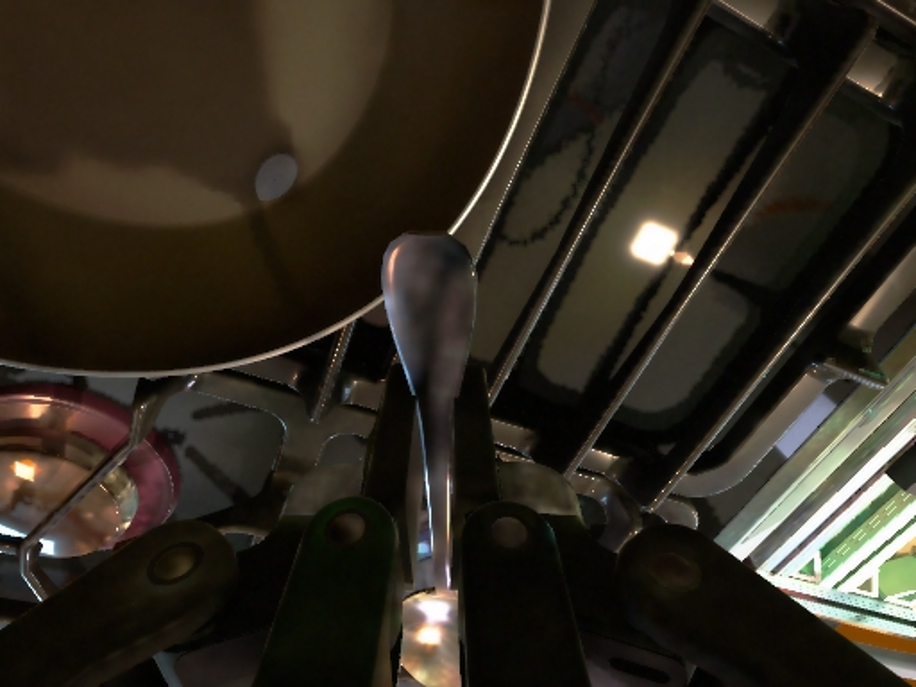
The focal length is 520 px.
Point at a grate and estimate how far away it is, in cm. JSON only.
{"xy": [829, 38], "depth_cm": 16.4}
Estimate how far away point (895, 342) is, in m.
0.28
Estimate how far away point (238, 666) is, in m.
0.06
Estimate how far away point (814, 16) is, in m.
0.17
